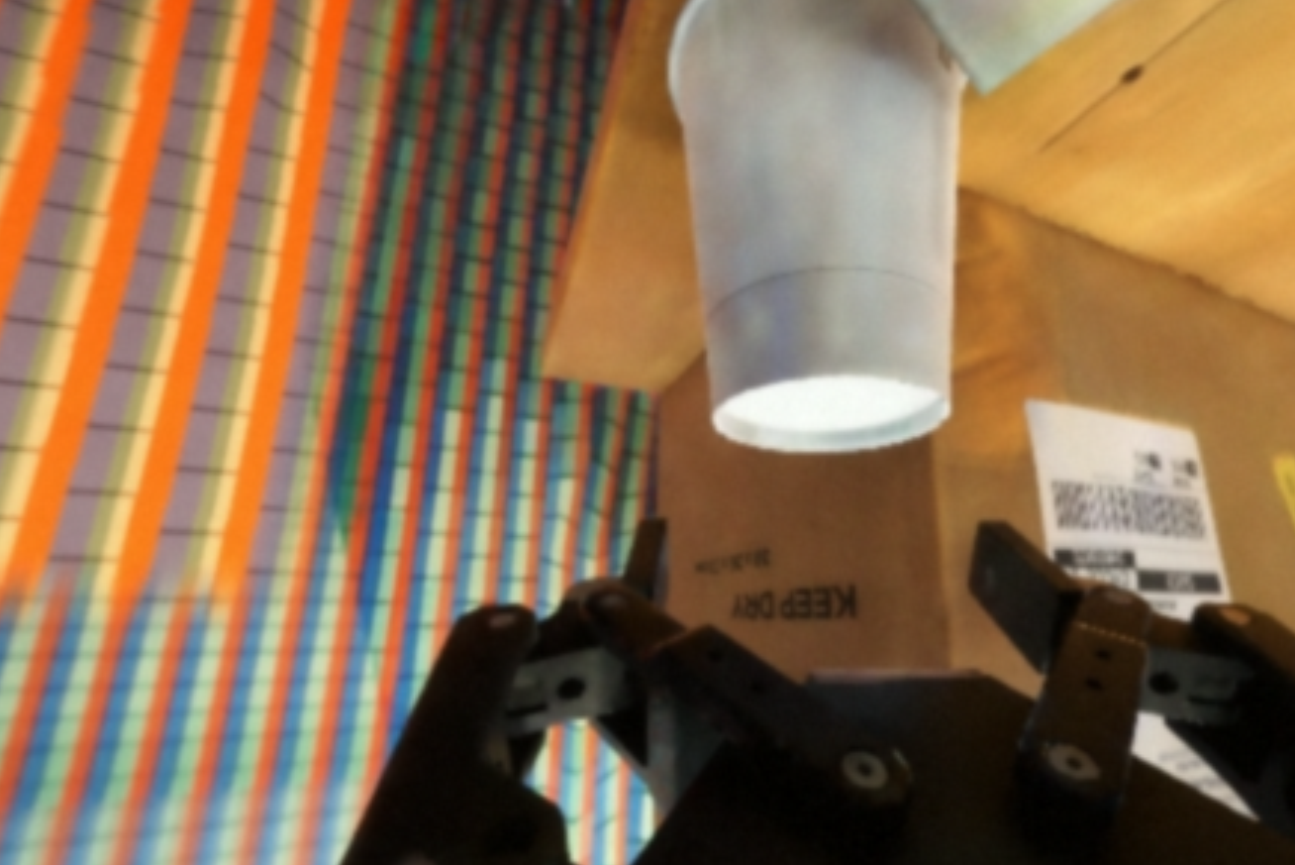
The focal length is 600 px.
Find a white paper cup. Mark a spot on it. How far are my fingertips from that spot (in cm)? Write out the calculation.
Where the fingertips would meet: pixel (815, 530), depth ≈ 17.3 cm
White paper cup: pixel (865, 313), depth ≈ 13.0 cm
Forward = object depth - fingertip depth = 13.0 - 17.3 = -4.3 cm
Right of the fingertips ≈ 0.6 cm
Down from the fingertips ≈ -5.1 cm
Distance = √(forward² + right² + down²) = √((-4.3)² + 0.6² + (-5.1)²) = 6.7 cm
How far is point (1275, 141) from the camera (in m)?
0.208
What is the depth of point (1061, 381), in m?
0.221
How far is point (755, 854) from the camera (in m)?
0.068
